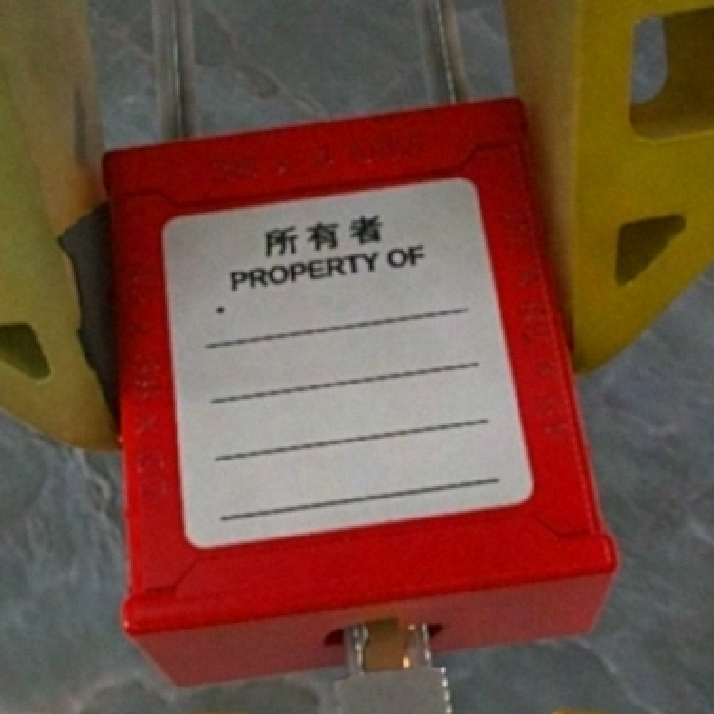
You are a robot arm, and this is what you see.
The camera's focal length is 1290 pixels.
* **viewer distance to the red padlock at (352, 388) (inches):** 4.1
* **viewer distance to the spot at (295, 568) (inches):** 3.8
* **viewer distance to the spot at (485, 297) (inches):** 4.2
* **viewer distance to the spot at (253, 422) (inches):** 4.0
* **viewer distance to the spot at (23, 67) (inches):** 3.7
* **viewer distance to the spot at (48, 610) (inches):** 7.7
